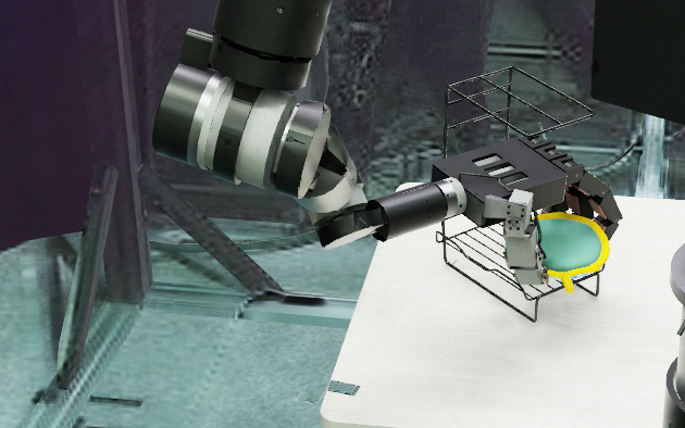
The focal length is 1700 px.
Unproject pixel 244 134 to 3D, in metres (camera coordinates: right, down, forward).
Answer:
(-0.095, -0.078, 1.651)

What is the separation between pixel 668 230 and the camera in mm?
2357

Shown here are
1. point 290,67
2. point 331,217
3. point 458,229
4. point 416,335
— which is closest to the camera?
point 290,67

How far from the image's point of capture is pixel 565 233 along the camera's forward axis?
2.144 m

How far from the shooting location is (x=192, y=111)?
1658 mm

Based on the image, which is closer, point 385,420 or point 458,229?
point 385,420

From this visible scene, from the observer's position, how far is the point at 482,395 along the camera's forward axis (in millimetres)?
2027

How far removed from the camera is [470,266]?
7.507 ft

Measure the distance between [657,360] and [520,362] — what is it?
6.63 inches

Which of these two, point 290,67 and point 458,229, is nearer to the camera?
point 290,67

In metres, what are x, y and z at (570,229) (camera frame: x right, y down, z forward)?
(0.289, 0.020, 2.151)

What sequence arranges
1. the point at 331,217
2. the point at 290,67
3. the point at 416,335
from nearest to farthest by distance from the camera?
the point at 290,67, the point at 331,217, the point at 416,335

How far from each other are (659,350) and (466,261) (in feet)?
1.046

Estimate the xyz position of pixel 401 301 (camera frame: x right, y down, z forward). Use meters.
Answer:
(0.077, 0.114, 2.217)

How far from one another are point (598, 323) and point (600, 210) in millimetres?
145

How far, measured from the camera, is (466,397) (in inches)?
79.76

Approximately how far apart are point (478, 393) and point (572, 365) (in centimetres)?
13.0

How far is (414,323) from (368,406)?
19.0 cm

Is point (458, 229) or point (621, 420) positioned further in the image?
point (458, 229)

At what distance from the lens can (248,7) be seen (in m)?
1.611

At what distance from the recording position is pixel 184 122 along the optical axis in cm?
166.0

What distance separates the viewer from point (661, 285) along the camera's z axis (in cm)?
223.3

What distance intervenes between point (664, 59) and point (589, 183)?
652 mm
